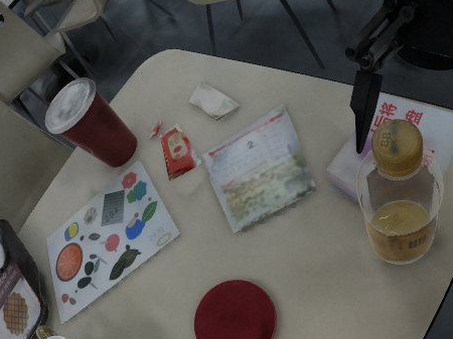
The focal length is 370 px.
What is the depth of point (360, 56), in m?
0.251
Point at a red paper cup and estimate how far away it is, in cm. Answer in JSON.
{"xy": [111, 148], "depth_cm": 50.0}
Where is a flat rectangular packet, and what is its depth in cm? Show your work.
Location: (261, 165)
Edge pixels: (215, 191), (300, 146)
Size in the image = sqrt((300 - 215)**2 + (191 - 146)**2) = 96 px
True size ~ 11.2 cm
Depth = focal length * true size / size in the image = 370 * 11.2 / 96 = 43.2 cm
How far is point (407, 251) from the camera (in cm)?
26.3
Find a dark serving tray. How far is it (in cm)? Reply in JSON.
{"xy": [33, 278], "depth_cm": 45.7}
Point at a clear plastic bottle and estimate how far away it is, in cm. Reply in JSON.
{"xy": [402, 209], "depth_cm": 20.7}
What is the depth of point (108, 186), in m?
0.520
